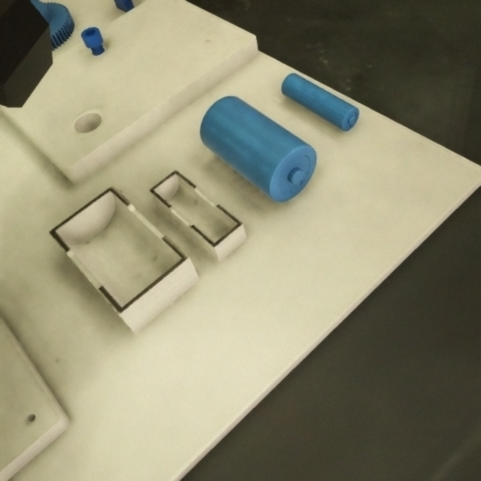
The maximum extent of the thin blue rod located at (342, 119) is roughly 2.0 inches.
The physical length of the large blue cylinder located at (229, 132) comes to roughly 2.6 inches.
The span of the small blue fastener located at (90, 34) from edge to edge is 0.5 inches.
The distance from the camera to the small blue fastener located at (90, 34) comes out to 13.3 inches.
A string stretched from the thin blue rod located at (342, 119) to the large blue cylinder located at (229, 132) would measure 2.5 inches.
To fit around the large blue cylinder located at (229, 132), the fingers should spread 1.2 inches.
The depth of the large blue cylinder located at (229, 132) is 10.0 inches.
